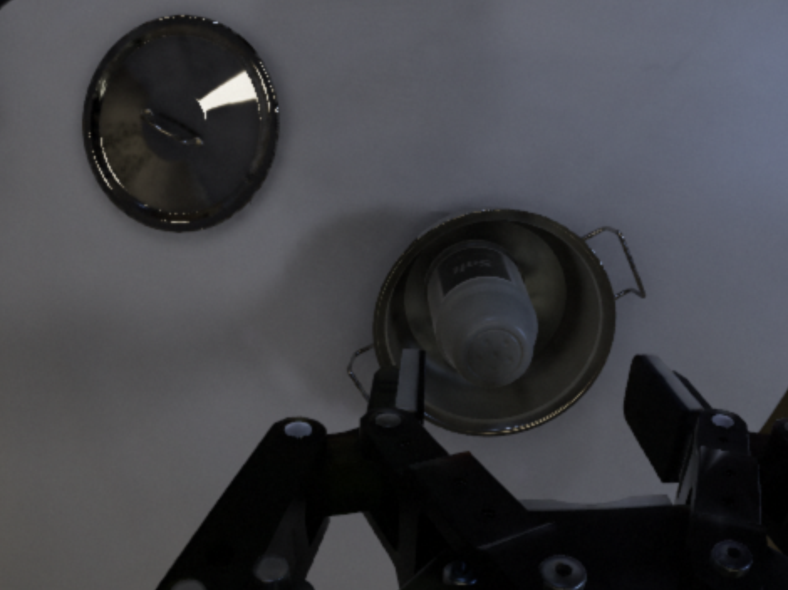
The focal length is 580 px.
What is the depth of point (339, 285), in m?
0.264
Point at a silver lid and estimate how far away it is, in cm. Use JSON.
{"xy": [171, 126], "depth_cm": 24.0}
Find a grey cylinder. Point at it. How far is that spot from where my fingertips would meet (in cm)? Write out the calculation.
Where the fingertips would meet: at (525, 374), depth: about 16.7 cm
Grey cylinder: at (475, 341), depth: about 19.0 cm
Forward = object depth - fingertip depth = 19.0 - 16.7 = 2.3 cm
Right of the fingertips: about -1.3 cm
Down from the fingertips: about -0.7 cm
Total distance = sqrt(forward^2 + right^2 + down^2) = sqrt(2.3^2 + (-1.3)^2 + (-0.7)^2) = 2.7 cm
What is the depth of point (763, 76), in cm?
23.0
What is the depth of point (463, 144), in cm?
24.5
